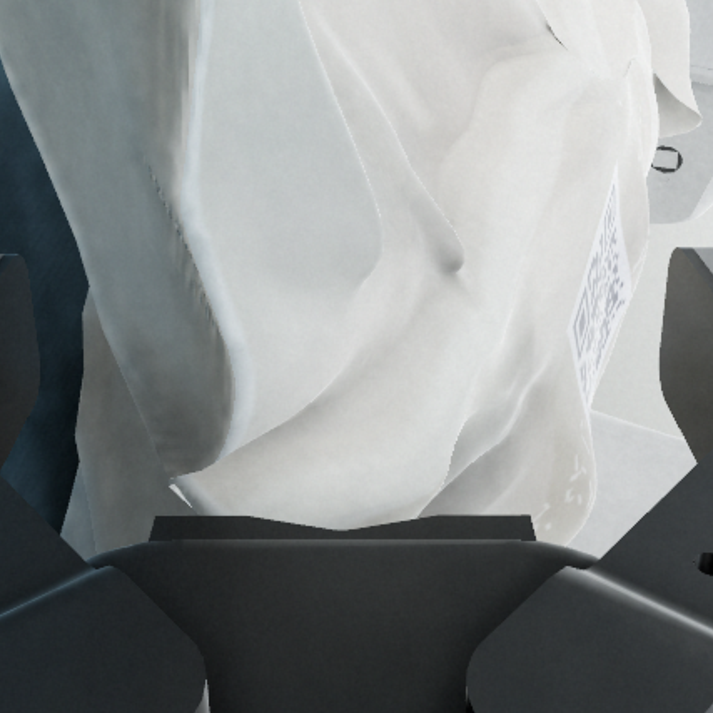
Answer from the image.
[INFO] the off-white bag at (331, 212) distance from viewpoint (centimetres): 9.8
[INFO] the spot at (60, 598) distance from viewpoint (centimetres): 7.0
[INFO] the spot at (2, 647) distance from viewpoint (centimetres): 6.6
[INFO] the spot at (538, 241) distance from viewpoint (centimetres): 15.4
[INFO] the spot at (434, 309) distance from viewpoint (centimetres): 12.5
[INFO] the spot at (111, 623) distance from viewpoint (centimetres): 6.8
